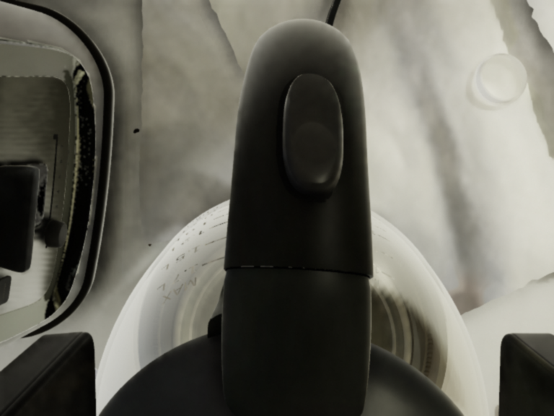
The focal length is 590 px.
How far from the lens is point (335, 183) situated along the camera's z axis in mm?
135

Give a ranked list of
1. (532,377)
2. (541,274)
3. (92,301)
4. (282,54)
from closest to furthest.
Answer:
(532,377), (282,54), (541,274), (92,301)

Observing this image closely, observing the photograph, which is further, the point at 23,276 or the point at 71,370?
the point at 23,276

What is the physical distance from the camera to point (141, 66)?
0.333 meters

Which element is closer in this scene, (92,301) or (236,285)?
(236,285)

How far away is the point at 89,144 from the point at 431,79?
181 millimetres

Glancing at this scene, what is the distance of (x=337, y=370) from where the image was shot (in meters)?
0.130

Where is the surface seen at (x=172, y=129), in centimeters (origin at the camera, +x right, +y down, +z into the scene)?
(-5.9, -4.4, 33.4)

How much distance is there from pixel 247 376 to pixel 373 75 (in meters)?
0.232

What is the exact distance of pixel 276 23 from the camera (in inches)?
12.61

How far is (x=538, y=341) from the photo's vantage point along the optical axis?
8.6 cm

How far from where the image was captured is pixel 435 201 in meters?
0.329

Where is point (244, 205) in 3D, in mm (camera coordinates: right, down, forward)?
(-7, -1, 138)

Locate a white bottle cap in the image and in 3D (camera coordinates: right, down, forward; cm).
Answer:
(492,82), at (10.9, -6.3, 30.1)

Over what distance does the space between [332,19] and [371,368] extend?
0.715ft

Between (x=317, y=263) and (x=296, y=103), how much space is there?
39 millimetres

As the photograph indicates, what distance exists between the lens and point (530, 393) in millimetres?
82

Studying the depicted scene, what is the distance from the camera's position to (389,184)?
333mm
